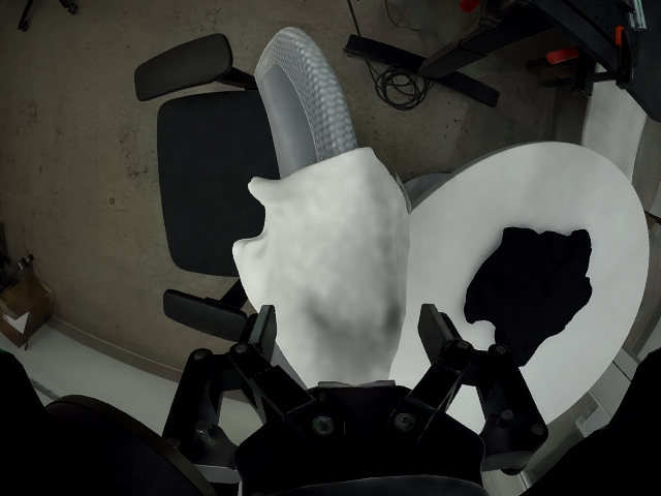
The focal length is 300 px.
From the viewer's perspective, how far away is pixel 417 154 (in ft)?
3.552

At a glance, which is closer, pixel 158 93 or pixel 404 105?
pixel 158 93

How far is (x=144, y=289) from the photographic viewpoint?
1.303 metres

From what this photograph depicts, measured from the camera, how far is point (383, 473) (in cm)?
7.1

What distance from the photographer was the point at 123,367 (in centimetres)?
134.5

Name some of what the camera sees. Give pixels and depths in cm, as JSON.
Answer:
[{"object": "black cloth", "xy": [516, 300], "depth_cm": 41.4}, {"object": "office chair", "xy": [237, 127], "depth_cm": 65.5}, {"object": "white cloth", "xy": [297, 266], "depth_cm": 18.4}]

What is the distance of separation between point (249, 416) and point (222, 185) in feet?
4.088

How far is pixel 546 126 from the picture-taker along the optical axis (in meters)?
1.014

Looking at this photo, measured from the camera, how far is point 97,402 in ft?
0.055

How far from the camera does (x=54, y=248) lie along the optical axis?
1.219 m

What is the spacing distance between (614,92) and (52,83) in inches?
94.16

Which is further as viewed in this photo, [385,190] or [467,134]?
[467,134]

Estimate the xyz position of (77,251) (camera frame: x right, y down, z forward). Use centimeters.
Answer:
(-137.4, 2.0, 122.6)

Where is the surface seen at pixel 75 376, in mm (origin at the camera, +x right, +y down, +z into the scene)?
(-1409, 711, 1126)

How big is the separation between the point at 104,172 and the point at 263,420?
146.7 centimetres

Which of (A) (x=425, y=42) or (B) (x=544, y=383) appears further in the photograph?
(A) (x=425, y=42)

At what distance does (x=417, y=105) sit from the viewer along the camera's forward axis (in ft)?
3.323

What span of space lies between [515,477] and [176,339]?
6.260 feet
